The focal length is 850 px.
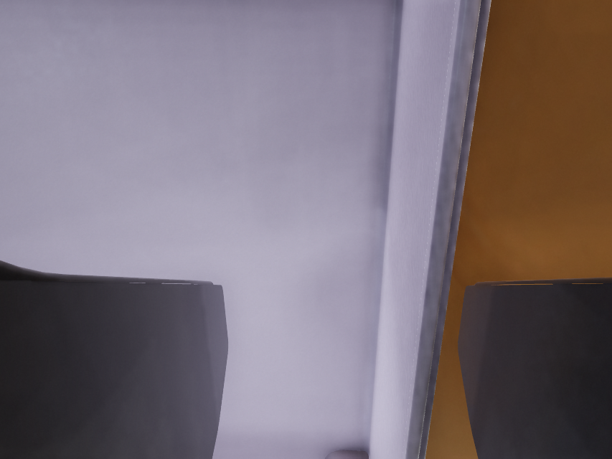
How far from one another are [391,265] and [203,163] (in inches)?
1.26

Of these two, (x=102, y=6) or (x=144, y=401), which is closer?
(x=144, y=401)

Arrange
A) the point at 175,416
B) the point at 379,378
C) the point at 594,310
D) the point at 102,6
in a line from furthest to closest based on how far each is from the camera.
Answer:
the point at 379,378 → the point at 102,6 → the point at 175,416 → the point at 594,310

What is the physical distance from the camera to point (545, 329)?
0.073 metres

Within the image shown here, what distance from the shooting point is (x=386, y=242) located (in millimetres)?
128

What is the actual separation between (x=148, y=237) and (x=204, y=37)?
0.037 m

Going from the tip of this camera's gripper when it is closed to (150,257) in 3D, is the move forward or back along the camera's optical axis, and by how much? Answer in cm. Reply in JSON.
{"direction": "forward", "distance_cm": 2.5}

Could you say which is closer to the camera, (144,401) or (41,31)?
(144,401)

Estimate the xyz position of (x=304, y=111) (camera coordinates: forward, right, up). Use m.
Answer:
(0.119, 0.000, 0.017)

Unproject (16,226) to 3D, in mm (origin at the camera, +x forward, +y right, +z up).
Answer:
(136, -46, 1)

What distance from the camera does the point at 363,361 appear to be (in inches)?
5.93

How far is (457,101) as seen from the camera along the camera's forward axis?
2.42 inches

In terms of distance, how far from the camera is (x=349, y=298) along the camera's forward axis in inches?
5.56

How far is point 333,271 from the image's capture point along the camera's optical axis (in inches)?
5.42

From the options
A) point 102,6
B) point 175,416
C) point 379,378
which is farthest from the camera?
point 379,378

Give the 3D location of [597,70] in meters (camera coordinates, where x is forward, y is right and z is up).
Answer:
(0.116, 0.040, 0.022)

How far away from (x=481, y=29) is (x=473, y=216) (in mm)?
75

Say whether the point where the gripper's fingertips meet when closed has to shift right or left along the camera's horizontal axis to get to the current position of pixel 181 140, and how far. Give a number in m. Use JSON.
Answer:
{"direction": "left", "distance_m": 0.023}

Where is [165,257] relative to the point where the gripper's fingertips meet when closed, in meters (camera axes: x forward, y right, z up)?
(0.025, -0.028, 0.007)

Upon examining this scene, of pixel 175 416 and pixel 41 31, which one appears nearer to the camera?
pixel 175 416

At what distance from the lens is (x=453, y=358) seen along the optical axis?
0.153 metres

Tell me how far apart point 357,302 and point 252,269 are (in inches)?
0.73

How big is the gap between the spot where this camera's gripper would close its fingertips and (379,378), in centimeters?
2.8

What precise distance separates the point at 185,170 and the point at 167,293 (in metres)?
0.053

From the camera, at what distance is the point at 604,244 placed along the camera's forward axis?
13.5 centimetres

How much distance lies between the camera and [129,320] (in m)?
0.064
